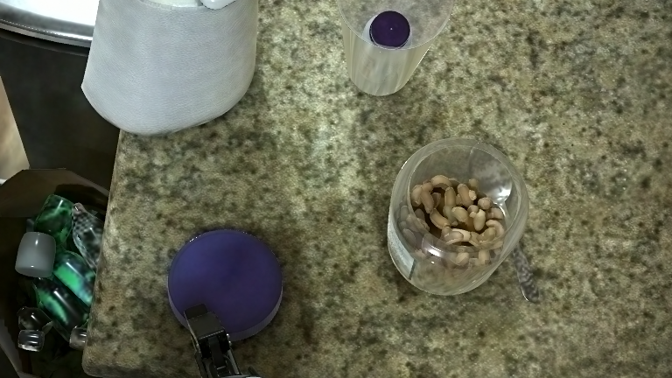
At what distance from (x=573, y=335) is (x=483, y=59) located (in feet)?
1.01

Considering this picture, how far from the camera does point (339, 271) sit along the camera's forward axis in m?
1.77

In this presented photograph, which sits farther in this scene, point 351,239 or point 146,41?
point 351,239

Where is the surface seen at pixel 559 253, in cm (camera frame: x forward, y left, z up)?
(178.7, -22.8, -6.6)

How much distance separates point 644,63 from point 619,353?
12.52 inches

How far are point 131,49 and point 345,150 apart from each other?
0.28 meters

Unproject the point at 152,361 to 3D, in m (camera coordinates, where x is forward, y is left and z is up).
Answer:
(1.727, 0.181, -0.170)

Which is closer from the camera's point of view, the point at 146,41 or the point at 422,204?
the point at 146,41

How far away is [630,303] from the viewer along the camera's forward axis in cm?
177.5

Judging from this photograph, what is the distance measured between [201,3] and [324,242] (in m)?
0.34

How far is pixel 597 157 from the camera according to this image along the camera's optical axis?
1821mm

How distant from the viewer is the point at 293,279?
1.76 meters

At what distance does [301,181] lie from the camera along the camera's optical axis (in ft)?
5.88

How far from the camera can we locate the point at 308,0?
73.08 inches

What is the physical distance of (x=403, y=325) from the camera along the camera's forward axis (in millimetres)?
1753

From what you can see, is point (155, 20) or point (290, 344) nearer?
point (155, 20)

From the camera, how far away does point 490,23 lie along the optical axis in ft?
6.11
